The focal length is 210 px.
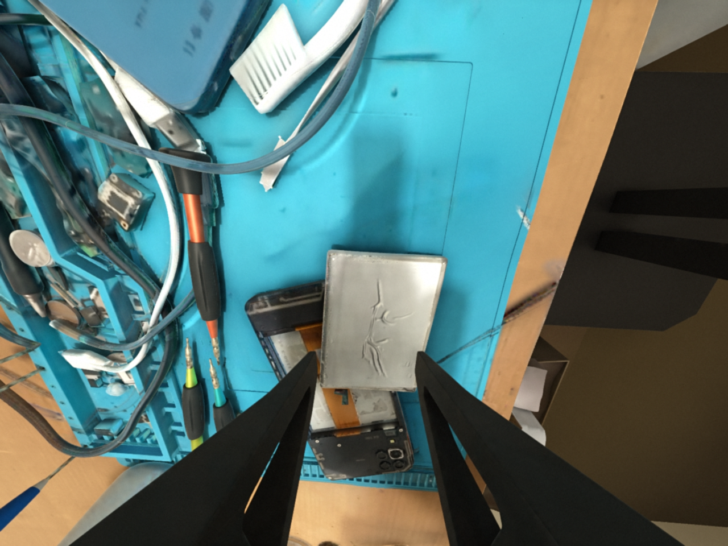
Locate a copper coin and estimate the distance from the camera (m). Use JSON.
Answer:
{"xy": [56, 313], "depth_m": 0.136}

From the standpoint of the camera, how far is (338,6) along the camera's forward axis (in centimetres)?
8.6

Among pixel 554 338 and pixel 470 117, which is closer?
pixel 470 117

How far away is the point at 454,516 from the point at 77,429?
26.3 centimetres

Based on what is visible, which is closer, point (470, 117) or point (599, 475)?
point (470, 117)

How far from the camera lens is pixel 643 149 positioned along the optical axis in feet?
1.590

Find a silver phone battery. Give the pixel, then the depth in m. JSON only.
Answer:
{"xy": [387, 314], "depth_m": 0.115}

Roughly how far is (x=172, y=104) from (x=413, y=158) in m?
0.106

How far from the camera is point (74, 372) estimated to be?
0.153 metres

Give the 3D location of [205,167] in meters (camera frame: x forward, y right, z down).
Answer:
(0.073, -0.054, -0.036)

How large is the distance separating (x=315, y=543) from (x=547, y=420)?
1371mm

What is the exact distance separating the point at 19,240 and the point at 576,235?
0.857 meters

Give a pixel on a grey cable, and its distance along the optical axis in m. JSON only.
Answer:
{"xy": [364, 29], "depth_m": 0.069}

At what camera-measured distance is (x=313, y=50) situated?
81 millimetres

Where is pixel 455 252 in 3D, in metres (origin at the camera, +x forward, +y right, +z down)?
(0.115, 0.049, -0.011)

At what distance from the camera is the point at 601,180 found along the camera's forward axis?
0.508 metres

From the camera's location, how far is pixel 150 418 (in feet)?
0.501

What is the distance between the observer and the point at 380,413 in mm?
150

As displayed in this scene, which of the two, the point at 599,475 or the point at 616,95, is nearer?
the point at 616,95

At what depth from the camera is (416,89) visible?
0.307ft
